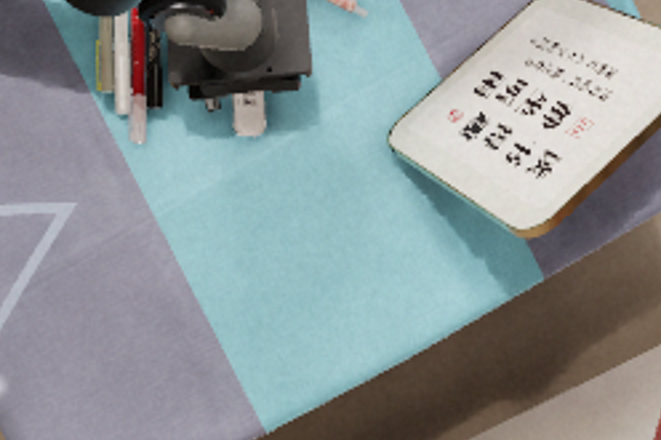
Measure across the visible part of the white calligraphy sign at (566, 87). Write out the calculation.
Real size ≈ 19.7 cm
Edge pixels: (455, 194), (639, 19)
Apparent size = √((639 - 455)² + (194 - 19)²) = 254 px
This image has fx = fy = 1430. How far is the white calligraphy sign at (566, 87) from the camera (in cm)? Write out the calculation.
Depth = focal length × real size / apparent size = 1430 × 19.7 / 254 = 110.9 cm
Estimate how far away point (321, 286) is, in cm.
115.2
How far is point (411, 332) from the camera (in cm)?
116.0
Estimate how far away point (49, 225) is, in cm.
111.8
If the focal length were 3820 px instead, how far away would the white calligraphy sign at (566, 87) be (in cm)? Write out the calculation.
Depth = focal length × real size / apparent size = 3820 × 19.7 / 254 = 296.3 cm
